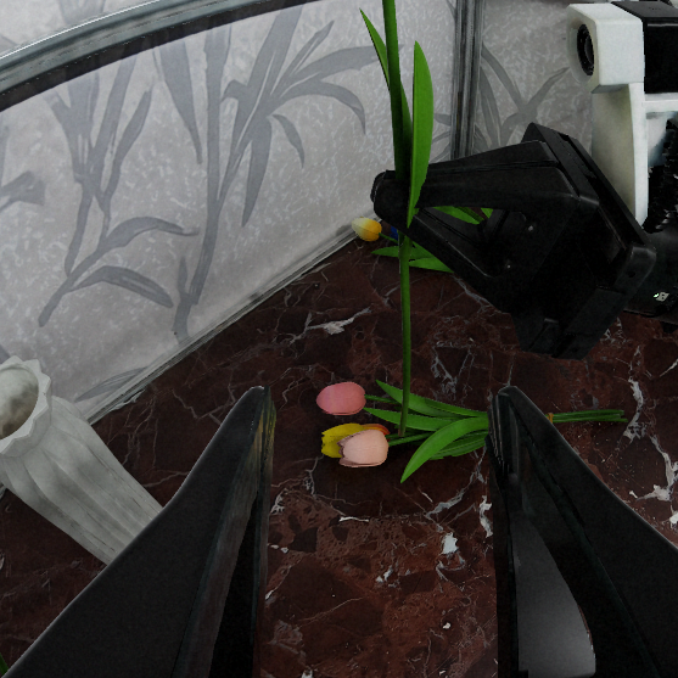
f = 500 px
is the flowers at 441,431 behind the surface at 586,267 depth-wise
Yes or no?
yes
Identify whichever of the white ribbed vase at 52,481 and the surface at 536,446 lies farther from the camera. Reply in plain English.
Checking the white ribbed vase at 52,481 against the surface at 536,446, the farther from the camera turns out to be the white ribbed vase at 52,481.
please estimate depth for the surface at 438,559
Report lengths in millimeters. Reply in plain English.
Along the camera's viewing axis, the surface at 438,559 is 414 mm out.
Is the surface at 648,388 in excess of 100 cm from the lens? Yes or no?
no
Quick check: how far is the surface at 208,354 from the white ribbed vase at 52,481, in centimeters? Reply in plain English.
Measured in 3D, the distance from the surface at 208,354 to the white ribbed vase at 52,481 is 32.1 cm.
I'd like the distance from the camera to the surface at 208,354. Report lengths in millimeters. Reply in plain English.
The surface at 208,354 appears at a camera distance of 586 mm.
